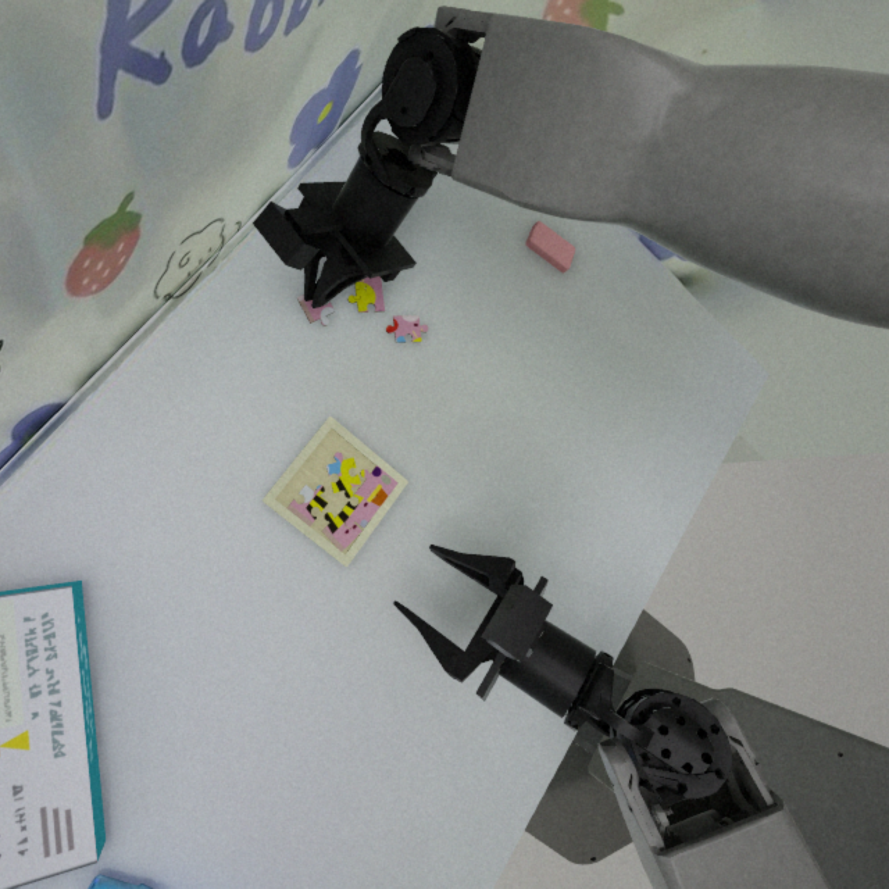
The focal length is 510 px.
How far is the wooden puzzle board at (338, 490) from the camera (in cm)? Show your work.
Actual span ≈ 10.7 cm
Edge pixels: (304, 533), (371, 450)
Span in pixels = √((371 − 304)² + (533 − 450)²) = 107 px
Depth = focal length × actual span ÷ span in pixels = 510 × 10.7 ÷ 107 = 51.0 cm
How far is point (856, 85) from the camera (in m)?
0.23
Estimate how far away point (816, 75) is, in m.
0.24
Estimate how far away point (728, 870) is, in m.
0.32
